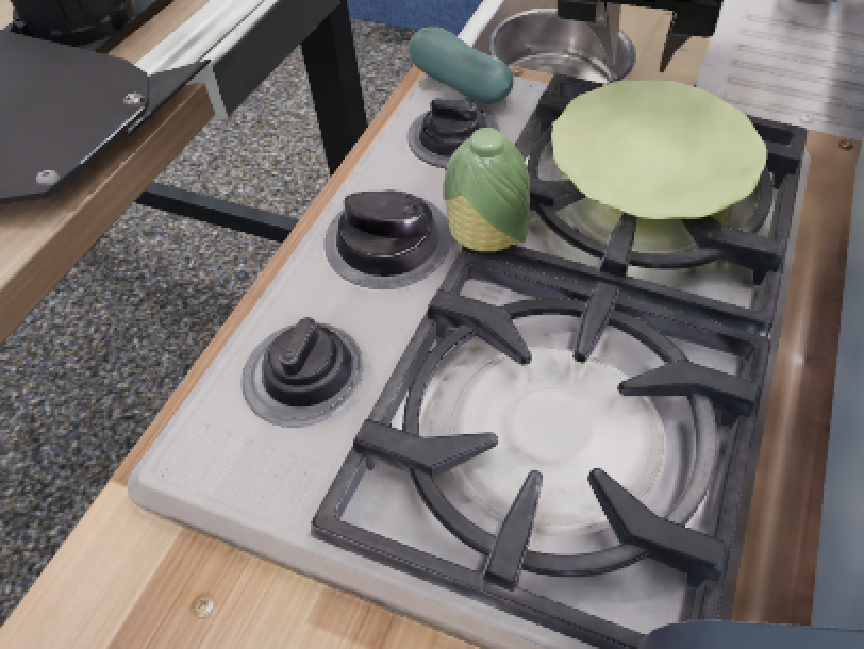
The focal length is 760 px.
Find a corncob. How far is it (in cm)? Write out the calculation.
Position in the image: (501, 171)
Edge pixels: (486, 128), (486, 251)
Size in pixels = 251 - 128 = 123 px
True size ≈ 5.3 cm
Distance from the camera = focal length × true size / size in pixels = 760 × 5.3 / 123 = 32.7 cm
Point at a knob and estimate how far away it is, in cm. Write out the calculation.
Position in the image: (381, 220)
Edge pixels: (336, 233), (438, 233)
Size in pixels = 438 - 336 = 102 px
True size ≈ 4.5 cm
Distance from the camera = focal length × true size / size in pixels = 760 × 4.5 / 102 = 33.5 cm
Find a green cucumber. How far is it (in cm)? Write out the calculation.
Position in the image: (450, 60)
Edge pixels: (448, 87), (471, 47)
Size in pixels = √((471 - 448)² + (87 - 47)²) = 46 px
True size ≈ 2.4 cm
Distance from the camera = focal length × true size / size in pixels = 760 × 2.4 / 46 = 39.7 cm
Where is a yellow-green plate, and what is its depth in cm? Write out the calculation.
Position in the image: (628, 164)
Edge pixels: (553, 150), (766, 150)
Size in pixels = 766 - 553 = 213 px
True size ≈ 9.6 cm
Distance from the camera = focal length × true size / size in pixels = 760 × 9.6 / 213 = 34.3 cm
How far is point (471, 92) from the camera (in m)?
0.402
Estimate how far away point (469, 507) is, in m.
0.270
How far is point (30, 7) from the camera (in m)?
0.445
